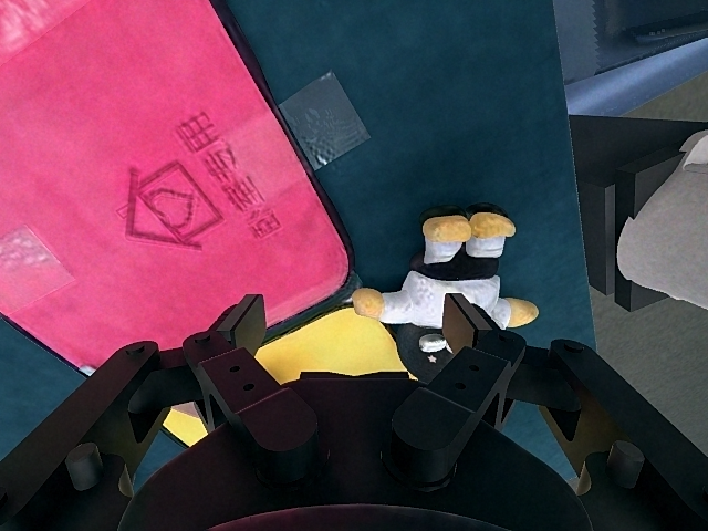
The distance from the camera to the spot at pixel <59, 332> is 0.290 m.
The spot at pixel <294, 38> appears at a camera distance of 0.215 m.
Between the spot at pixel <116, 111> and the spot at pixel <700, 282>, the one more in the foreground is the spot at pixel <116, 111>.
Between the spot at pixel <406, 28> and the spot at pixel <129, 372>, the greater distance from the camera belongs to the spot at pixel <406, 28>.
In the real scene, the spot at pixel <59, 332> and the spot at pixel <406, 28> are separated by 0.390 m, point to point.
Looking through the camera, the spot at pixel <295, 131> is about 0.241 m away.
